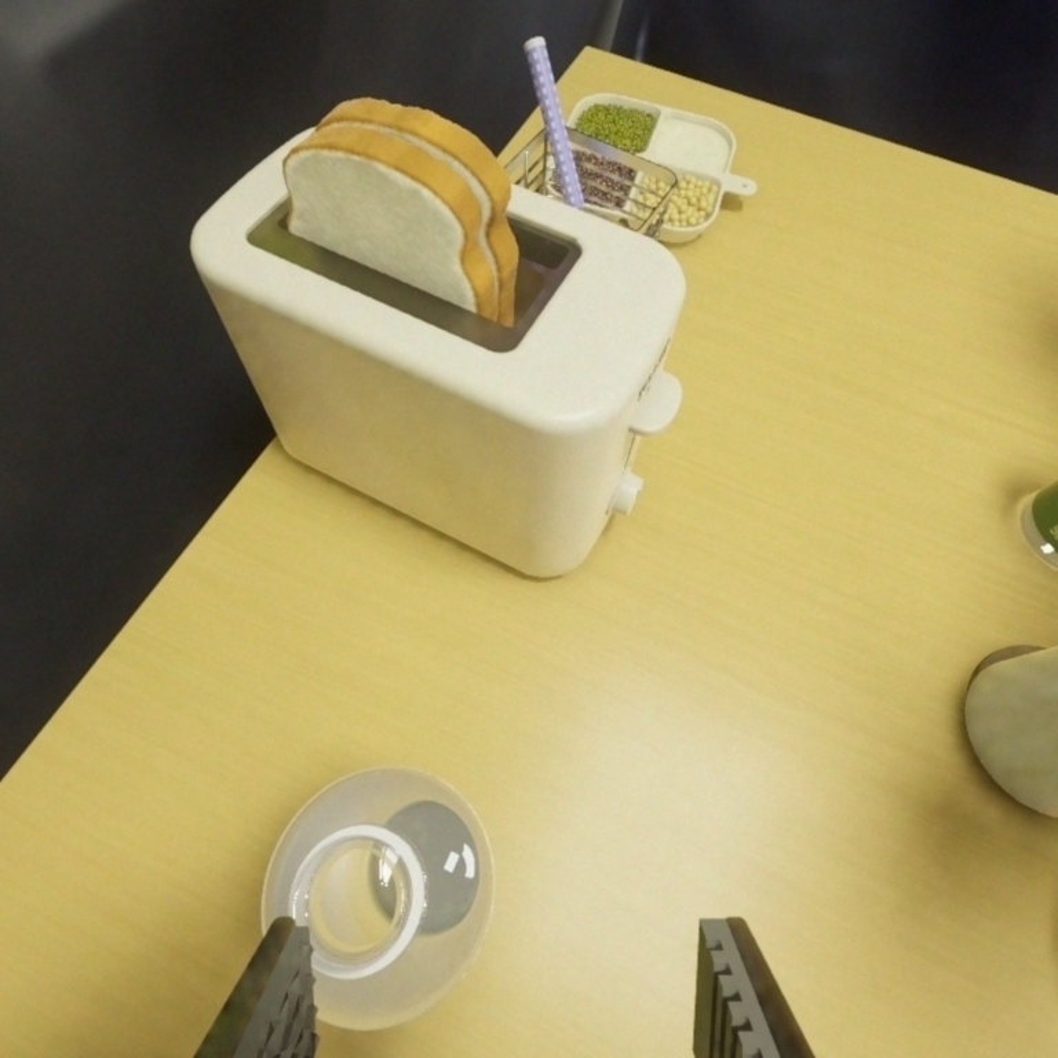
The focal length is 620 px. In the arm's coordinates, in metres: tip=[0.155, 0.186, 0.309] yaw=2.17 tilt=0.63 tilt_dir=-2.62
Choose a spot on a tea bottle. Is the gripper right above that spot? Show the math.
Tea bottle: pixel (350, 867)
Where the gripper would land: (495, 880)
Offset right in the picture ≈ -0.061 m
Offset up in the picture ≈ 0.009 m
Picture right, in the arm's axes = (cos(yaw), sin(yaw)) = (cos(2.17), sin(2.17)) = (-0.564, 0.826)
Picture up, in the arm's axes = (-sin(yaw), cos(yaw)) = (-0.826, -0.564)
Move = offset right × picture right + offset up × picture up = -0.061 × (-0.564, 0.826) + 0.009 × (-0.826, -0.564) = (0.027, -0.055) m
Target = tip + move = (0.155, 0.186) + (0.027, -0.055) = (0.182, 0.131) m
Length of the move = √(0.027² + (-0.055)²) = 0.061 m
Lined up (within 0.02 m)? 0.061 ≥ 0.02, so no
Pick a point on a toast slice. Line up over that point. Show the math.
Toast slice: pixel (329, 190)
Where the gripper would land: (495, 880)
Offset right in the picture ≈ -0.078 m
Offset up in the picture ≈ 0.262 m
Picture right, in the arm's axes = (cos(yaw), sin(yaw)) = (cos(2.17), sin(2.17)) = (-0.564, 0.826)
Picture up, in the arm's axes = (-sin(yaw), cos(yaw)) = (-0.826, -0.564)
Move = offset right × picture right + offset up × picture up = -0.078 × (-0.564, 0.826) + 0.262 × (-0.826, -0.564) = (-0.172, -0.212) m
Target = tip + move = (0.155, 0.186) + (-0.172, -0.212) = (-0.017, -0.026) m
Length of the move = √((-0.172)² + (-0.212)²) = 0.273 m
Lined up already (within 0.02 m)? 0.273 ≥ 0.02, so no
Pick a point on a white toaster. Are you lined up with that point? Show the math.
White toaster: pixel (452, 424)
Where the gripper would land: (495, 880)
Offset right in the picture ≈ -0.026 m
Offset up in the picture ≈ 0.189 m
Picture right, in the arm's axes = (cos(yaw), sin(yaw)) = (cos(2.17), sin(2.17)) = (-0.564, 0.826)
Picture up, in the arm's axes = (-sin(yaw), cos(yaw)) = (-0.826, -0.564)
Move = offset right × picture right + offset up × picture up = -0.026 × (-0.564, 0.826) + 0.189 × (-0.826, -0.564) = (-0.141, -0.128) m
Target = tip + move = (0.155, 0.186) + (-0.141, -0.128) = (0.014, 0.058) m
Length of the move = √((-0.141)² + (-0.128)²) = 0.190 m
Lined up (within 0.02 m)? 0.190 ≥ 0.02, so no
